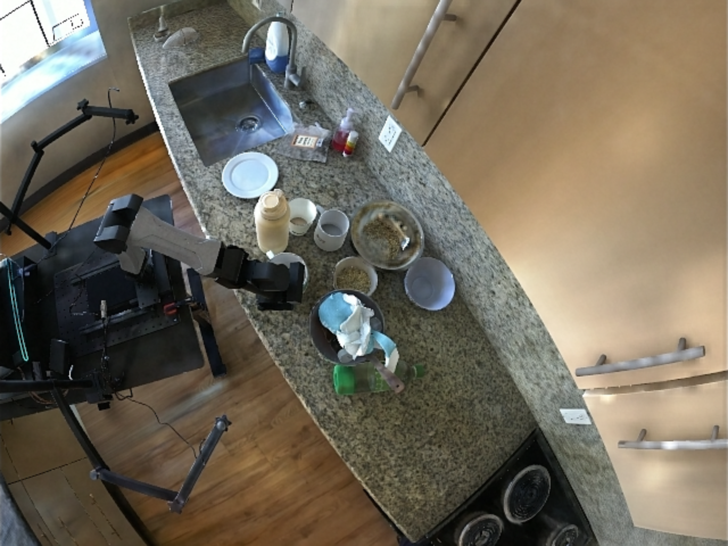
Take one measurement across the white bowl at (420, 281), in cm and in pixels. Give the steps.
Actual span: about 15.6 cm
Opposite edges: (412, 301), (447, 267)
Apparent span = sqrt((447 - 412)^2 + (301 - 267)^2) = 49 px
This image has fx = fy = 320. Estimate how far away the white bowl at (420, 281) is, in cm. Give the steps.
Distance = focal length * actual span / apparent span = 320 * 15.6 / 49 = 101.9 cm
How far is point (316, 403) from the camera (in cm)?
82.8
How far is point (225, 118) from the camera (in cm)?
123.0
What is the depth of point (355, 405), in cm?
85.2
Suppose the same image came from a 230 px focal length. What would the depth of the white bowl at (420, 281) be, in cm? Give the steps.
Distance = focal length * actual span / apparent span = 230 * 15.6 / 49 = 73.2 cm
